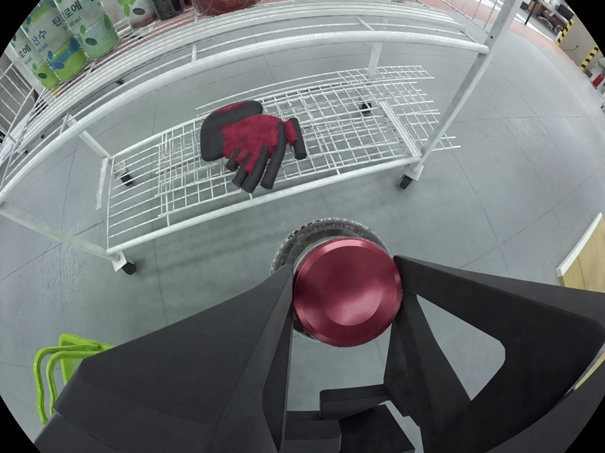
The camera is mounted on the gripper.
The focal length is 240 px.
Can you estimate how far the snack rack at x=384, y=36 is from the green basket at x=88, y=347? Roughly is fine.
~53 cm
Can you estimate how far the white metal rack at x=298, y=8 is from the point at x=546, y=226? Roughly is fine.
~90 cm
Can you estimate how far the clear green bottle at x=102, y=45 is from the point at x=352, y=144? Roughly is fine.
~56 cm
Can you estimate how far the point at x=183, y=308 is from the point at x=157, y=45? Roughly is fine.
~47 cm
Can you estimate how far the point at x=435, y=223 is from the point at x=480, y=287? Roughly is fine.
~54 cm
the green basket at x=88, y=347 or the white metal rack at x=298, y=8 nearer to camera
The white metal rack is the nearer one.
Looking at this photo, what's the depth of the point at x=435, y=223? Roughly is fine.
About 50 cm from the camera.
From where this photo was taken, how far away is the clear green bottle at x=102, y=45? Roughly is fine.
The depth is 17 cm.
